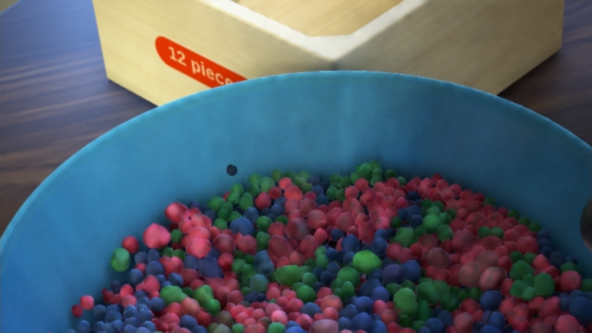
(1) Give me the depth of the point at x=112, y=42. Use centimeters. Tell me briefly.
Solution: Its depth is about 51.2 cm.
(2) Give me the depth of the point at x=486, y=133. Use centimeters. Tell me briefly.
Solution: Its depth is about 39.0 cm.
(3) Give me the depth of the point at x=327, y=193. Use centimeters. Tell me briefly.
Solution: Its depth is about 40.2 cm.
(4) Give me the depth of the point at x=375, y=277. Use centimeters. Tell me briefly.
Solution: Its depth is about 37.4 cm.
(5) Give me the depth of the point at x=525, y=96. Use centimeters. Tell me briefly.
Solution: Its depth is about 50.4 cm.
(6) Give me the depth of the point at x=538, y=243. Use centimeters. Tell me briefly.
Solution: Its depth is about 37.4 cm.
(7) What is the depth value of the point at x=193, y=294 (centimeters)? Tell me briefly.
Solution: Roughly 37.4 cm from the viewpoint.
